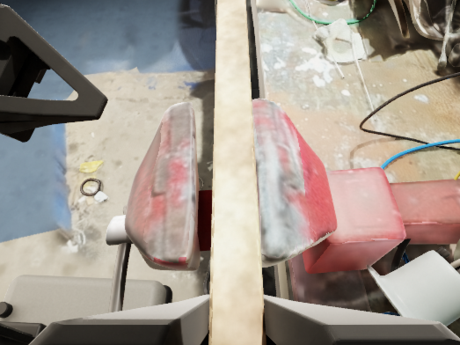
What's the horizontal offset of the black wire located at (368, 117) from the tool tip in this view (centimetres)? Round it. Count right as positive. 12
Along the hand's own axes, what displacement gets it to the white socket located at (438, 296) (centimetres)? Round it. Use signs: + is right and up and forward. (12, -3, 8)
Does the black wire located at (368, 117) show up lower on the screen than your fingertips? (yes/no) no
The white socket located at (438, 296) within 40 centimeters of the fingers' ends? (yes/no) yes
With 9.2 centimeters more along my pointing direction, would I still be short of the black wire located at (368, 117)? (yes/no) yes
